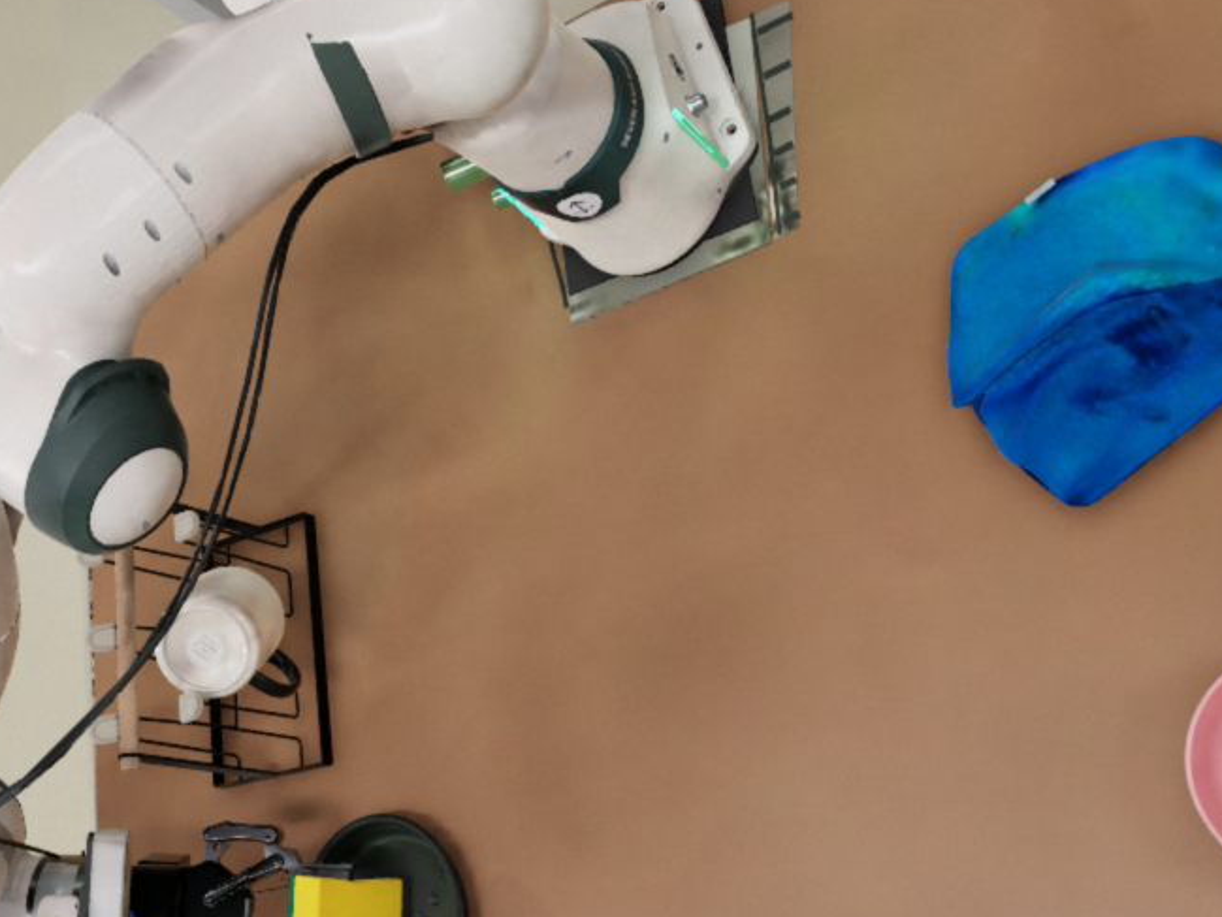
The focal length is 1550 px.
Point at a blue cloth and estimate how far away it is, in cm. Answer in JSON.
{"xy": [1109, 305], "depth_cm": 96.3}
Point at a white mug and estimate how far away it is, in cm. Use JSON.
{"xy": [192, 650], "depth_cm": 122.1}
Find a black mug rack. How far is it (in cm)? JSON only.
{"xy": [113, 729], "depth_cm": 125.8}
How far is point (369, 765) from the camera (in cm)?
129.5
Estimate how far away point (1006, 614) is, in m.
1.001
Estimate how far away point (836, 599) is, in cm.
107.2
